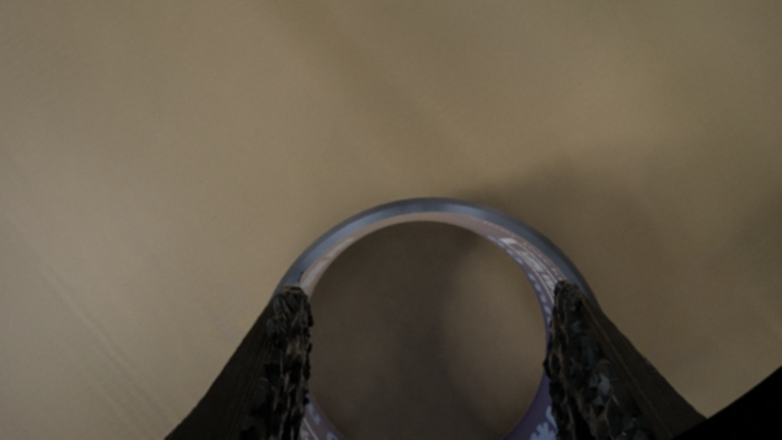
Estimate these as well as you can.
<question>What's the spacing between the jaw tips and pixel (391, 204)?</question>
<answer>35 millimeters</answer>
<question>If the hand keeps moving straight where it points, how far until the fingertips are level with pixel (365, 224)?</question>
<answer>31 millimeters</answer>
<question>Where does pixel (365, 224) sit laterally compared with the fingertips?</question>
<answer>13 millimeters left</answer>
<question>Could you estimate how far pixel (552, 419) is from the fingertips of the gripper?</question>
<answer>76 millimeters</answer>
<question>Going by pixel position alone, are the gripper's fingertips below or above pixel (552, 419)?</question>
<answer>above</answer>
